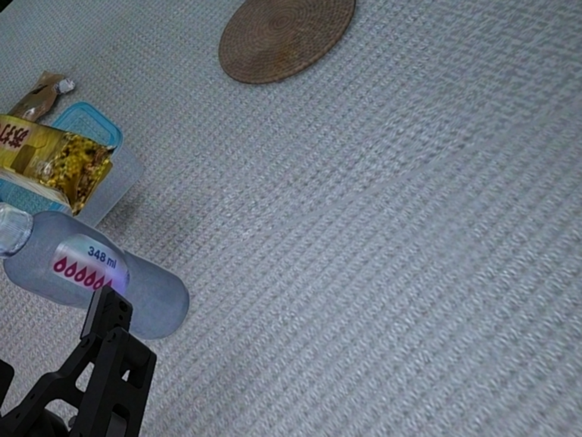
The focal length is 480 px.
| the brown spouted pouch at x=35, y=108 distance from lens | 26.2in. |
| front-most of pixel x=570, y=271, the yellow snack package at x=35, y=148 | Pixel x=570, y=271. |
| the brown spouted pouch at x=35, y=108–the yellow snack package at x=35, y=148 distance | 11.2in. |
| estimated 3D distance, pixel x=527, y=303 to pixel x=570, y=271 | 1.2in. |
